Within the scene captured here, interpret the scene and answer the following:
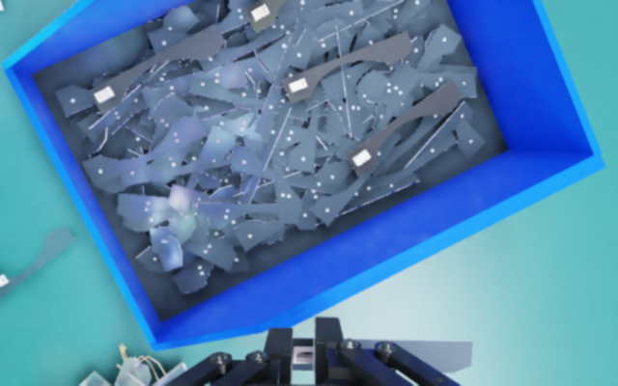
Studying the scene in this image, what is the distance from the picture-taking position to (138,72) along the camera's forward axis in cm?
26.4

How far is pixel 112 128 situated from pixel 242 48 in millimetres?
63

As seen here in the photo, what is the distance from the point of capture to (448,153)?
29.8 cm

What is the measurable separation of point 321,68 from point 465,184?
78mm

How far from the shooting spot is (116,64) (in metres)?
0.273

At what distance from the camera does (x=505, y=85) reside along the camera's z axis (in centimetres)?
27.6

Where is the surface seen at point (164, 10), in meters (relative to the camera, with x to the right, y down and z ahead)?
(-0.058, -0.074, 0.267)

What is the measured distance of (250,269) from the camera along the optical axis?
11.40 inches

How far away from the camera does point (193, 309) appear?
284 mm

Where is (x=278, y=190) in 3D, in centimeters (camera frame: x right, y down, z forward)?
(-1.3, -0.1, 28.1)

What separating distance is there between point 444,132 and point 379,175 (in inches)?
1.35

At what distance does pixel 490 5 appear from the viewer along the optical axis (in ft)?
0.843

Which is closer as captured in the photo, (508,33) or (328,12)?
(508,33)

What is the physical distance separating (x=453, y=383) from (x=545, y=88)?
136mm

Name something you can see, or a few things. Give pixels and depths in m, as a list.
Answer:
- flat gray-brown strip [308,79]: 0.274 m
- flat dark gray strip [54,244]: 0.301 m

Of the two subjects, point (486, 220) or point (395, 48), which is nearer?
point (486, 220)

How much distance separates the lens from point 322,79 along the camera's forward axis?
0.919ft
